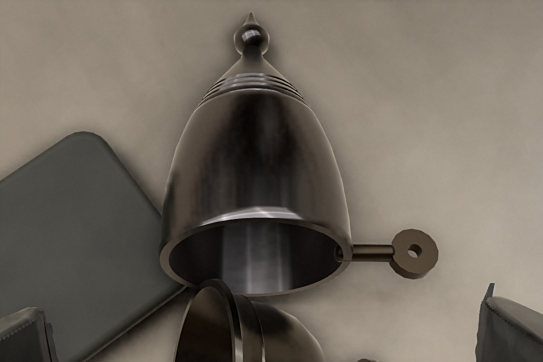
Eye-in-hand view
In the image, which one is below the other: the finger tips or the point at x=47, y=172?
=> the finger tips
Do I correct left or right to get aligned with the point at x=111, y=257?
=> left
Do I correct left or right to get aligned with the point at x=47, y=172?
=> left
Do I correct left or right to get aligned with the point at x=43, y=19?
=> left
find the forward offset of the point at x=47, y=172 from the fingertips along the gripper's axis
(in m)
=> approximately 0.080 m
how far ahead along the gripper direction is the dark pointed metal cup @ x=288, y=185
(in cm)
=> approximately 5.0 cm
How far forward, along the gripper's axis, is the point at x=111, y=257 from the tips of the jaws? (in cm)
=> approximately 6.8 cm
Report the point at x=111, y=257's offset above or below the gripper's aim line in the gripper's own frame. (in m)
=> 0.023 m down
